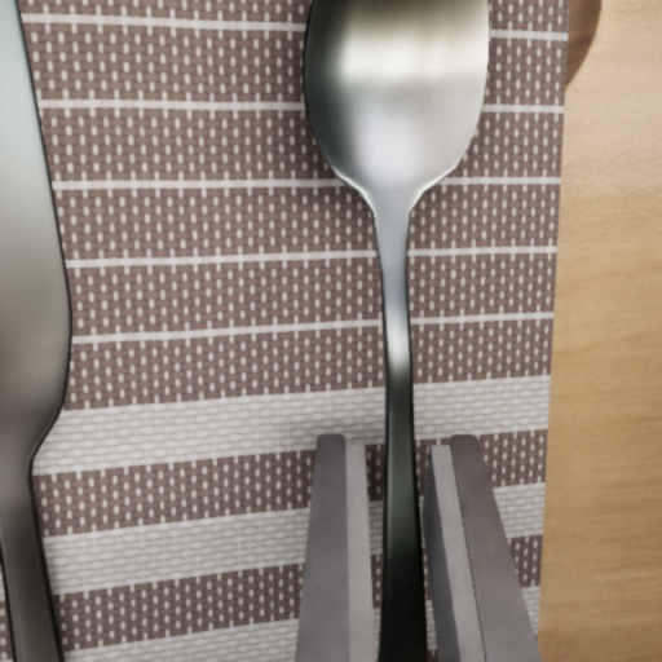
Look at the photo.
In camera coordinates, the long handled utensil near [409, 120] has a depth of 11.4 cm.
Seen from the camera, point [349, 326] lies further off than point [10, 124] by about 2.0 cm.
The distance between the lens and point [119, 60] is 12.2 cm.
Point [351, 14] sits 10.9 cm from the camera.
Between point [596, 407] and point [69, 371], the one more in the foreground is point [69, 371].
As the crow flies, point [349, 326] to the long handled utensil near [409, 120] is 4.0 cm.
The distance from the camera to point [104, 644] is 13.9 cm.
